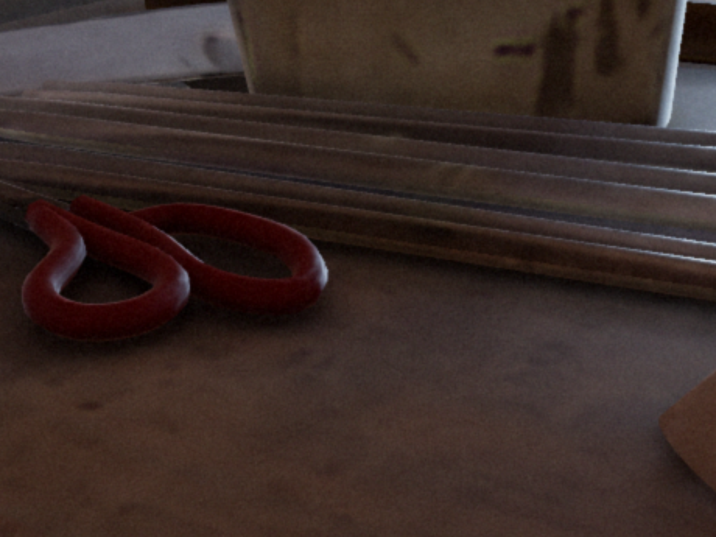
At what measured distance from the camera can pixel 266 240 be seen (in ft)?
1.340

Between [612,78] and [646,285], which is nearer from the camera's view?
[646,285]

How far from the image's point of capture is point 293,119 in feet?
1.611

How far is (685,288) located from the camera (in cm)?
38.5

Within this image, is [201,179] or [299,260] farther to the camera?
[201,179]

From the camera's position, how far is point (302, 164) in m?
0.452

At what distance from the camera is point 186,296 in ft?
1.228

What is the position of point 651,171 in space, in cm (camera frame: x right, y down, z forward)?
(8.8, -2.9, 42.9)

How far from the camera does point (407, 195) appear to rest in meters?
0.444

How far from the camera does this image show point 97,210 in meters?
0.427

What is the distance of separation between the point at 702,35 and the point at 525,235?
303mm

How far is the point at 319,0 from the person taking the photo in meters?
0.506

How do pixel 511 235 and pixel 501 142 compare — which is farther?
pixel 501 142

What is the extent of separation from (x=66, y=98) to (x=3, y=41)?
146mm

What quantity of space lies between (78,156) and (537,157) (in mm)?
152

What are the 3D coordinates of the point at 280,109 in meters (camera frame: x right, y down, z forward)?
(-0.026, -0.054, 0.496)

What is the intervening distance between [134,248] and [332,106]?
12.9 centimetres
